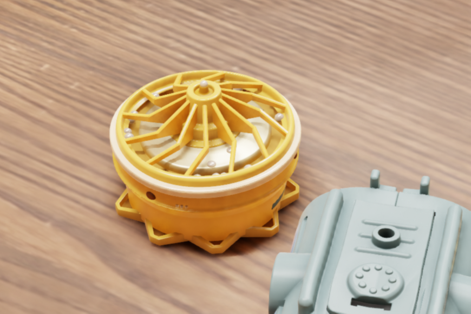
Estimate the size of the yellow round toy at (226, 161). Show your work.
Physical size: about 4.9 cm
Opposite edges: (112, 158), (296, 164)
Apparent size = sqrt((296 - 112)^2 + (164 - 158)^2) = 184 px
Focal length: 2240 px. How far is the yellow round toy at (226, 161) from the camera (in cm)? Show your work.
Depth = focal length * physical size / apparent size = 2240 * 4.9 / 184 = 59.7 cm
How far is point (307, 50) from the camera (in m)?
0.666
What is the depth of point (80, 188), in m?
0.618
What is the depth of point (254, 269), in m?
0.590
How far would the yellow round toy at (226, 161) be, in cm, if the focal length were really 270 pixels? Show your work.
Depth = focal length * physical size / apparent size = 270 * 4.9 / 184 = 7.2 cm
